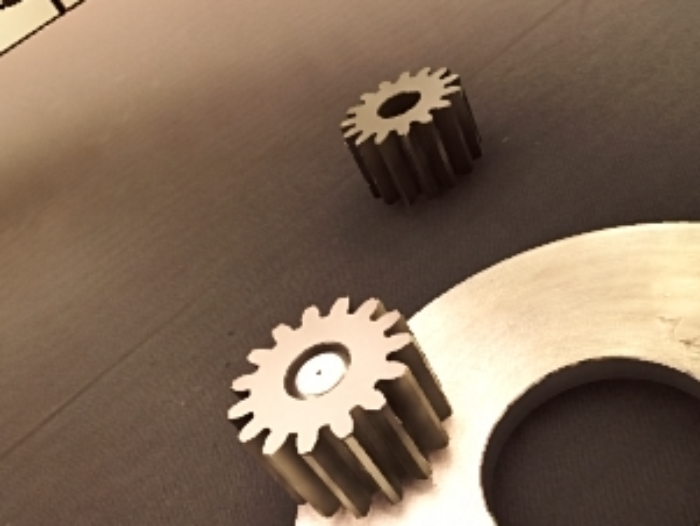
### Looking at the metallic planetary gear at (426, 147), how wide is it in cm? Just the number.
4.1

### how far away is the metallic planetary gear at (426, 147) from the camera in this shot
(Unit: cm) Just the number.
22.7

